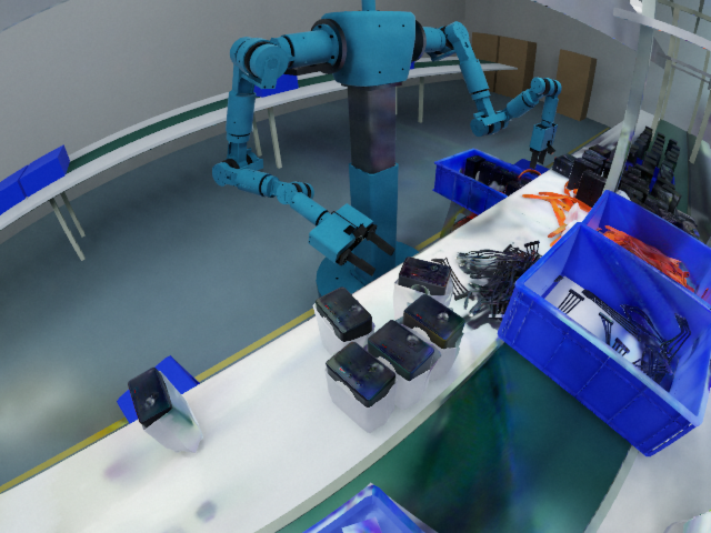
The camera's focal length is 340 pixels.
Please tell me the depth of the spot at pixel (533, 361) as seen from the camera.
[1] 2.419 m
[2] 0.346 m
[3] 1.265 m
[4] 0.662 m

[4] 0.662 m

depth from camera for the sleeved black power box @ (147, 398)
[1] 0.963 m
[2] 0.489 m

[2] 0.489 m

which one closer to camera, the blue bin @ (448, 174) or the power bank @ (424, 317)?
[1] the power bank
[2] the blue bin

[1] the power bank

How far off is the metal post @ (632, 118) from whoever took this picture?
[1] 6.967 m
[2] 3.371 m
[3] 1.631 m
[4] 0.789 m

[4] 0.789 m

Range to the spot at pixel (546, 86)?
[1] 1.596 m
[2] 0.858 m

[2] 0.858 m

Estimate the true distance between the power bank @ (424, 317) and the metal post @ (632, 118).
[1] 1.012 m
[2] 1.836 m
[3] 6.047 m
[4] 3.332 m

[1] 1.012 m

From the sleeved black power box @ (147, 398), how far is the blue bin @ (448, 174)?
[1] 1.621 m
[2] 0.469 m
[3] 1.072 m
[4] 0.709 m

[1] 1.621 m

